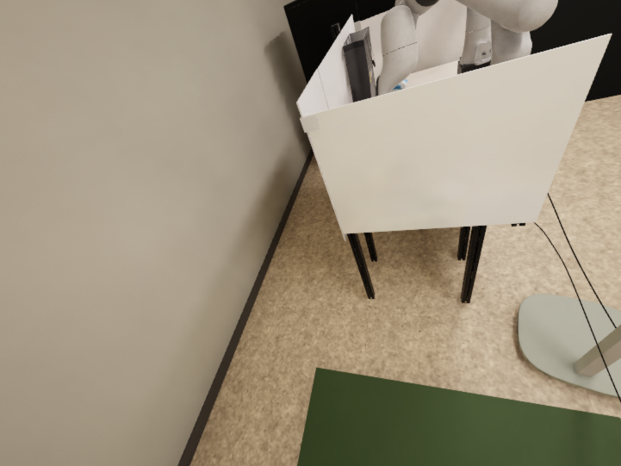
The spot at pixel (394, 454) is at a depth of 1.07 metres.
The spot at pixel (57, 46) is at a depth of 0.92 metres.
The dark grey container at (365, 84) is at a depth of 1.42 metres.
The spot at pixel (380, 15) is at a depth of 1.65 metres.
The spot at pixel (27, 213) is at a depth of 0.81 metres.
